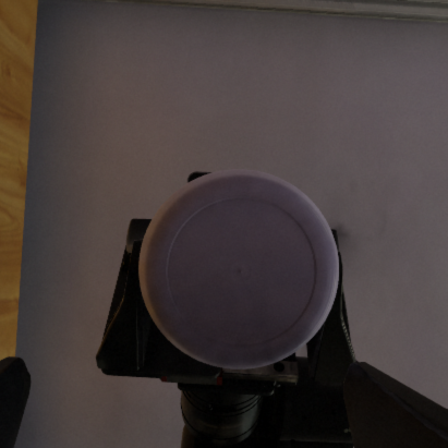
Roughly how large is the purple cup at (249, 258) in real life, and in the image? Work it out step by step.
Physical span ~ 5.5 cm
Opposite edges: (168, 340), (309, 198)
Span in the image = sqrt((309 - 168)**2 + (340 - 198)**2) = 200 px
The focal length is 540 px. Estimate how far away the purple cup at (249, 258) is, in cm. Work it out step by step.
Distance from the camera = focal length * physical span / span in the image = 540 * 5.5 / 200 = 14.8 cm
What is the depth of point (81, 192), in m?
0.83
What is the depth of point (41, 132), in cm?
83.4
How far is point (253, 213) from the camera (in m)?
0.15
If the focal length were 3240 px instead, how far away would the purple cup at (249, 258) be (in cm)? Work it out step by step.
Distance from the camera = focal length * physical span / span in the image = 3240 * 5.5 / 200 = 89.1 cm
